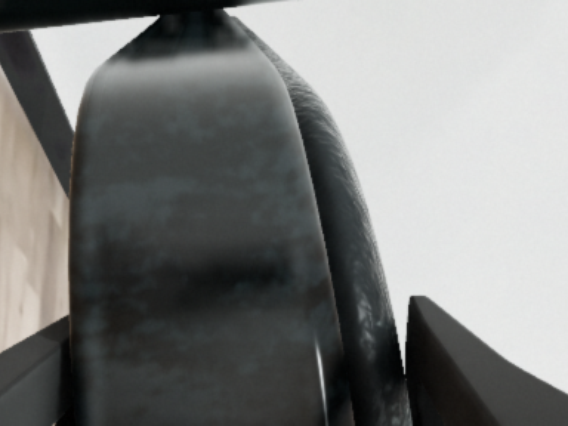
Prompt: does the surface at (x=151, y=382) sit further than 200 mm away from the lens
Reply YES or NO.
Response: NO

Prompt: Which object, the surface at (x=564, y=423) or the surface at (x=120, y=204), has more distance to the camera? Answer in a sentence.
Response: Of the surface at (x=564, y=423) and the surface at (x=120, y=204), the more remote from the camera is the surface at (x=120, y=204).

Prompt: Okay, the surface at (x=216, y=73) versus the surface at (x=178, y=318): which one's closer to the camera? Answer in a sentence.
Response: Between the surface at (x=216, y=73) and the surface at (x=178, y=318), the lens is nearest to the surface at (x=178, y=318).

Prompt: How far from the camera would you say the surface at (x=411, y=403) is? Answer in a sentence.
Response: The estimated depth of the surface at (x=411, y=403) from the camera is 119 mm.

